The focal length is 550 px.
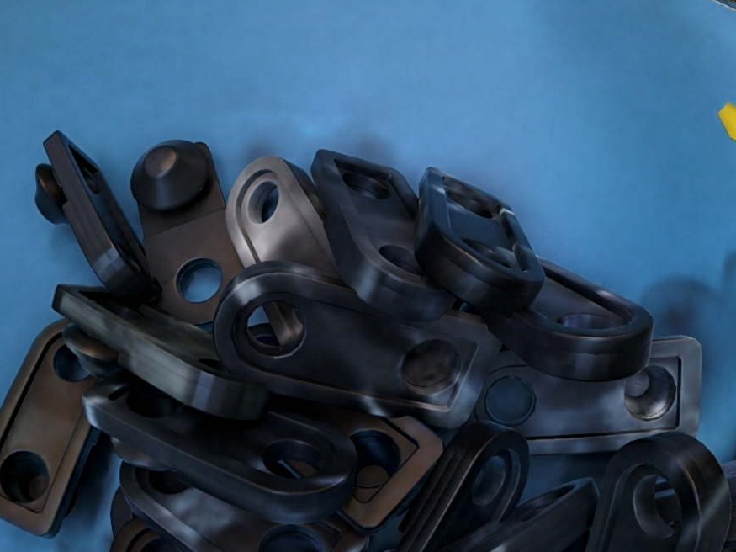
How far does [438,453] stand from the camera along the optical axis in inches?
3.40

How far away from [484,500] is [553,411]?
2.1cm

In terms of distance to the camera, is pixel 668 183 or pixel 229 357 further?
pixel 668 183

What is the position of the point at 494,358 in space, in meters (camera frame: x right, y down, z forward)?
(0.021, 0.014, 0.090)

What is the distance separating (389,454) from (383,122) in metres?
0.079

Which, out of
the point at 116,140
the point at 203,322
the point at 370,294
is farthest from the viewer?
the point at 116,140

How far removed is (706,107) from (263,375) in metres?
0.141

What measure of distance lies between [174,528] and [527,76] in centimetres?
13.4

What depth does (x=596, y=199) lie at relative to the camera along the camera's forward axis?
0.122 m

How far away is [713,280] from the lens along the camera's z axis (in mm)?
114

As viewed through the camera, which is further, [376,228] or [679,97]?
[679,97]

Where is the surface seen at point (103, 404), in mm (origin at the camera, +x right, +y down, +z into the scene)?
(-43, 21, 81)

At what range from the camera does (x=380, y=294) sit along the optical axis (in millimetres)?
81

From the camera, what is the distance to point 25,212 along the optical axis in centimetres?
12.4

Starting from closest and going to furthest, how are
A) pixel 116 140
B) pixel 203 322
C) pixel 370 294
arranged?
pixel 370 294
pixel 203 322
pixel 116 140

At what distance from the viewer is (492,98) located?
134 mm

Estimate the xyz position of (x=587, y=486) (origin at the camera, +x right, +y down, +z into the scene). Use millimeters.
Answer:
(36, 35, 81)

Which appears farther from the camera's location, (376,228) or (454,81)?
(454,81)

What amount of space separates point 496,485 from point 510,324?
33mm

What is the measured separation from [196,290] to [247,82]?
5.9cm

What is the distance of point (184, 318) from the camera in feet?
0.353

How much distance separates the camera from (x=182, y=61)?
0.465 ft

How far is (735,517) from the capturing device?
0.070 m
